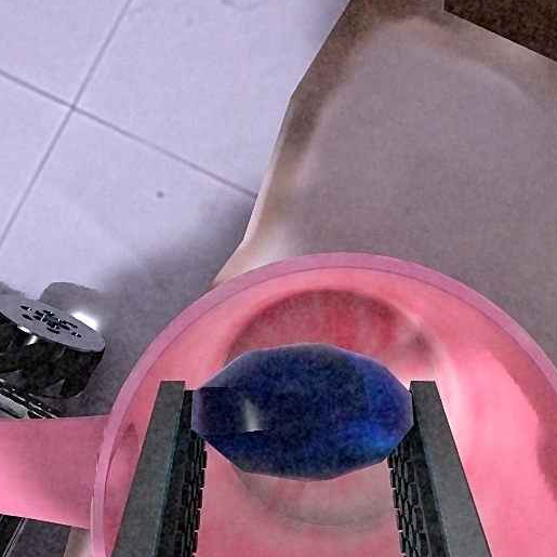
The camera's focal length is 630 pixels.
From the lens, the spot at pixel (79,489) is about 19 cm away.
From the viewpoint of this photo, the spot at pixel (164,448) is 11 cm away.
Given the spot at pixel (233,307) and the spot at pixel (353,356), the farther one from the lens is the spot at pixel (233,307).
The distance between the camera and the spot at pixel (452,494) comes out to 10 cm.
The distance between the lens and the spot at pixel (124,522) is 10 cm.
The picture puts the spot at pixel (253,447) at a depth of 9 cm.
